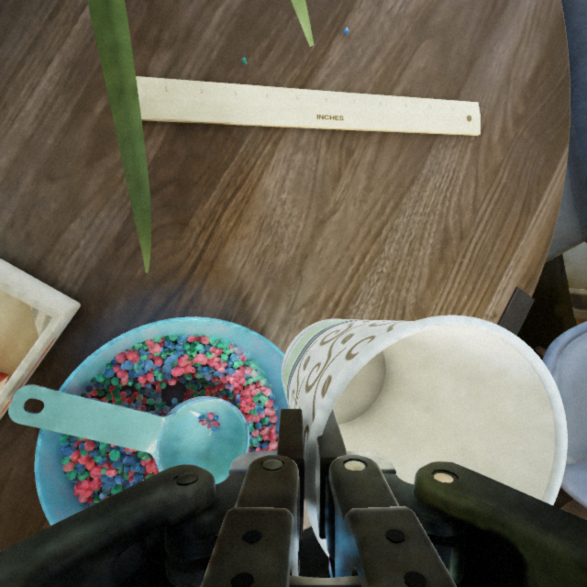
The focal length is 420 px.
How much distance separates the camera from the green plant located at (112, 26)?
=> About 15.3 cm
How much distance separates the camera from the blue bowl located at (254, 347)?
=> About 29.4 cm
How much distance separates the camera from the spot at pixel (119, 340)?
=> About 25.0 cm
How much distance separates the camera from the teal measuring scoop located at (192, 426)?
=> About 29.7 cm
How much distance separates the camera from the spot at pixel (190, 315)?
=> About 32.7 cm
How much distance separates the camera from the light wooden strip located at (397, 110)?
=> About 36.5 cm
